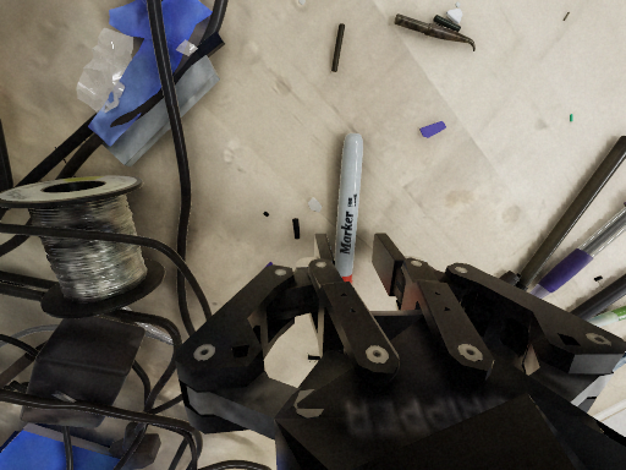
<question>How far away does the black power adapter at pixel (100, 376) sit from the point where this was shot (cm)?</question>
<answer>15.5</answer>
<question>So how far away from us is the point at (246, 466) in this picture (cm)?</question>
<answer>21.7</answer>
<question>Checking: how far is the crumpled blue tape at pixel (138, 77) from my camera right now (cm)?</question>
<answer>13.4</answer>
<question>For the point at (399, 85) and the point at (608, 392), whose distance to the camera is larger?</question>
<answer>point at (608, 392)</answer>
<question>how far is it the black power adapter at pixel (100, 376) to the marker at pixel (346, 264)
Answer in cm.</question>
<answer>15.3</answer>
